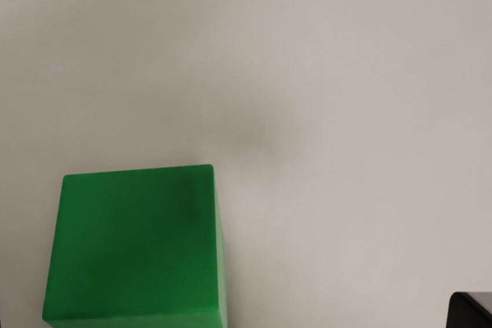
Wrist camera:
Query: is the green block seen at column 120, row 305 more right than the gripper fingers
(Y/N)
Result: N
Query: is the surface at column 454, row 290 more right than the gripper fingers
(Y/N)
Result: Y
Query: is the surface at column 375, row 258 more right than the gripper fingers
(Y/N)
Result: Y
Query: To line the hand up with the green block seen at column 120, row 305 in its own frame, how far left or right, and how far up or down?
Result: 2.7 cm to the left; 1.8 cm down
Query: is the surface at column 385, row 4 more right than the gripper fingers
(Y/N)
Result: Y
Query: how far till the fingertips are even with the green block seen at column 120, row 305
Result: 4.5 cm
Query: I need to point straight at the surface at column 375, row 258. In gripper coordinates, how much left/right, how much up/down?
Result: 6.1 cm to the right; 2.6 cm down
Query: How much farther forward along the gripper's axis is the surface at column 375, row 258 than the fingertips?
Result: 10.0 cm
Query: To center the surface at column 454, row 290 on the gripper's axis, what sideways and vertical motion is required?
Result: 8.7 cm to the right; 3.4 cm down
